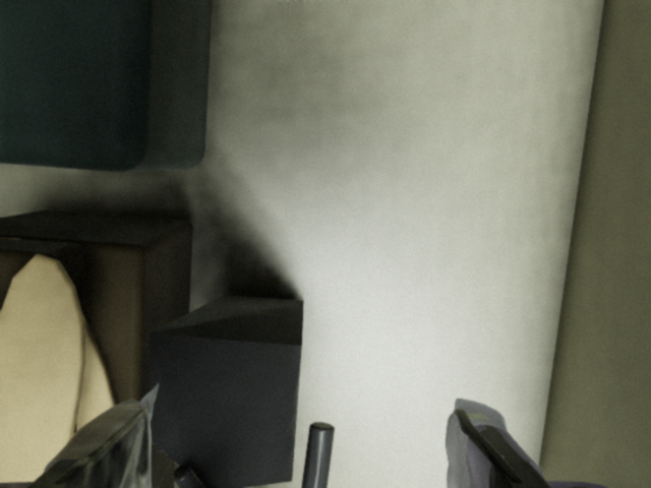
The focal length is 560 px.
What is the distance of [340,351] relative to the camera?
1.025ft

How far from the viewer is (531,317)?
31.4cm

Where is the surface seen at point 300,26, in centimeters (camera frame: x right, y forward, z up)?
(-1.3, 28.7, 11.2)

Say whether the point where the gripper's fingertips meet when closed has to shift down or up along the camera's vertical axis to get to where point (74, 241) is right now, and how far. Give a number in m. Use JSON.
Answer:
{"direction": "up", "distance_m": 0.046}

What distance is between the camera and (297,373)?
23.2 cm

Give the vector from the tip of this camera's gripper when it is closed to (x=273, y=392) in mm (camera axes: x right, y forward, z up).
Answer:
(-15, 86, -13)

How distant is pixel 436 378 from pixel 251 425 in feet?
0.471

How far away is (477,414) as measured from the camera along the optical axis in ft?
0.354

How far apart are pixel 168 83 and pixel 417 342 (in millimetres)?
192

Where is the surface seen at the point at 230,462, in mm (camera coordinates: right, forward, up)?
(-34, 197, -77)

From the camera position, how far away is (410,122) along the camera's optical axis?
0.971 ft

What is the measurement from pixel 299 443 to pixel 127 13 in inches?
9.54

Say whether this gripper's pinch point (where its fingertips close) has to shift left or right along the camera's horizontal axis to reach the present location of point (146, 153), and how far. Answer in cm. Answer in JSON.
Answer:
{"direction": "left", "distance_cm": 5.4}

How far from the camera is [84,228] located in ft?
0.783

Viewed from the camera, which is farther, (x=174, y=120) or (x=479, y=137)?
(x=479, y=137)

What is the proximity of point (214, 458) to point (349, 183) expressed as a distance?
161 mm

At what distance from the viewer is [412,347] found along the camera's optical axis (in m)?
0.314

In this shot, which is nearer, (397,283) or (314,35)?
(314,35)

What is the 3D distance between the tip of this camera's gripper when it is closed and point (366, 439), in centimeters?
20.4

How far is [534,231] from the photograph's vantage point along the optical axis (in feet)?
1.006

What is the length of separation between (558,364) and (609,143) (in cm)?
12.3

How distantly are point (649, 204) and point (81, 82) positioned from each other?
228 mm

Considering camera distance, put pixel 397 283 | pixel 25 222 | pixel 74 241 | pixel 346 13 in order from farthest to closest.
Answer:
1. pixel 397 283
2. pixel 346 13
3. pixel 25 222
4. pixel 74 241

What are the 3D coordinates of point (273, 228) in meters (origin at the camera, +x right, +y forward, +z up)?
(-0.028, 0.301, 0.009)

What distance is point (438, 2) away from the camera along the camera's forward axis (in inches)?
11.33

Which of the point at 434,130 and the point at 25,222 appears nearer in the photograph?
the point at 25,222

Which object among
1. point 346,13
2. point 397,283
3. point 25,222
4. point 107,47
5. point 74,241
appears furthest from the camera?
point 397,283
